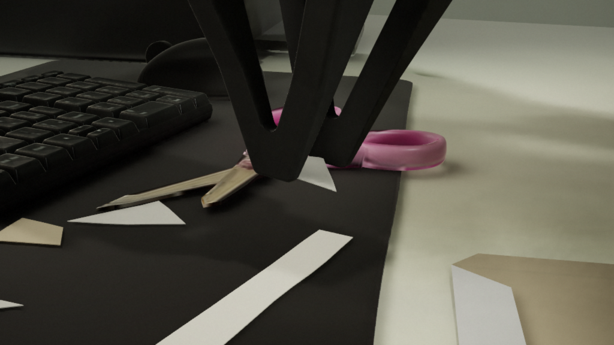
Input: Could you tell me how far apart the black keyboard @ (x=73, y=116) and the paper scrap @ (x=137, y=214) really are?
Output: 10.0 centimetres
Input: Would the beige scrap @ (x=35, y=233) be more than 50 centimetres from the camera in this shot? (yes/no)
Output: no
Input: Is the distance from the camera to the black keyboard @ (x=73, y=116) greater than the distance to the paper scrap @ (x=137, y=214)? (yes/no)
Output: yes
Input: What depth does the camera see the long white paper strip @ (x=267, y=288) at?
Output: 24.1 centimetres
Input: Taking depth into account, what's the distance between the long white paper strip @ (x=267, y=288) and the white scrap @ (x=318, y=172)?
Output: 3.8 centimetres
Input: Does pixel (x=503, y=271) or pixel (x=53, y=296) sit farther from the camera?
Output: pixel (x=503, y=271)
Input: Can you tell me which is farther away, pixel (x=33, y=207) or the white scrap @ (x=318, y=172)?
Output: pixel (x=33, y=207)
